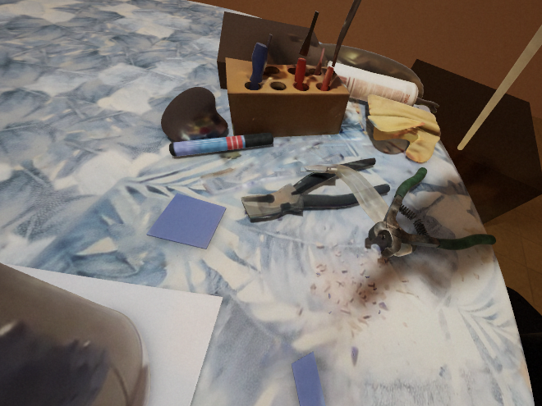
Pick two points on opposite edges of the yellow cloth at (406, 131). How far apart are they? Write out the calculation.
Actual size ≈ 13.3 cm
Endpoints: (368, 119), (437, 141)
Size in the image = √((437 − 368)² + (141 − 119)²) = 72 px
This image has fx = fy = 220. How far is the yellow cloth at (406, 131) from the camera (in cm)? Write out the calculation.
Depth = focal length × actual size ÷ size in the image = 220 × 13.3 ÷ 72 = 40.6 cm
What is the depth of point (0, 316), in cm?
8.1
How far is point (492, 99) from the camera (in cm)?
10.0
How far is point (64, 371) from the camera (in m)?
0.103
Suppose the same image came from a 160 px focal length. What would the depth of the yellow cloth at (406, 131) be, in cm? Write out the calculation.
Depth = focal length × actual size ÷ size in the image = 160 × 13.3 ÷ 72 = 29.6 cm
